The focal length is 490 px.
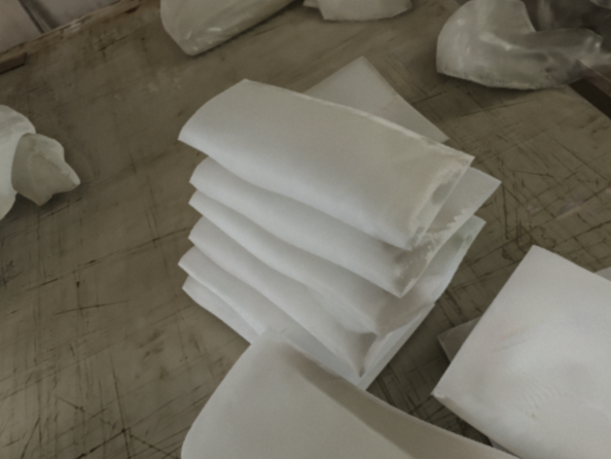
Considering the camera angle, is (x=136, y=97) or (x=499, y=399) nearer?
(x=499, y=399)

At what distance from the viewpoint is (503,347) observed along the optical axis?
0.488m

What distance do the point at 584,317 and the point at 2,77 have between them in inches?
61.27

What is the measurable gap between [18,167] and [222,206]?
0.602 meters

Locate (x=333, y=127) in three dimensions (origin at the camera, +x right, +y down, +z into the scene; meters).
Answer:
(0.032, -0.112, 0.541)

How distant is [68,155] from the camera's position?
43.33 inches

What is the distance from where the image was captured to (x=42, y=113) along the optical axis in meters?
1.242

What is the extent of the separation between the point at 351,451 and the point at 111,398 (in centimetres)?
40.7

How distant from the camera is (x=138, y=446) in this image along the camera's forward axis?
64.6 centimetres

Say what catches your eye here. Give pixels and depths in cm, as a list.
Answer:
- crumpled translucent plastic bag [484, 39]: 80.2 cm

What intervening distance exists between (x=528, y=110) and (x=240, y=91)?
496mm

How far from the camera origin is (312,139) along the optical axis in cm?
54.2

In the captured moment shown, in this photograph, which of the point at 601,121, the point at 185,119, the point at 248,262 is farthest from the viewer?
the point at 185,119

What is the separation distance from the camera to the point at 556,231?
0.668 meters

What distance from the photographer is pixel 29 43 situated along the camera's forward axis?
1514 mm

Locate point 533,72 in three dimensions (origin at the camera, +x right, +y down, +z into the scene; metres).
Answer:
(0.385, -0.264, 0.818)

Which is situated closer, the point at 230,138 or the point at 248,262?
the point at 230,138

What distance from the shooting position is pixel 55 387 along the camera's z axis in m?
0.739
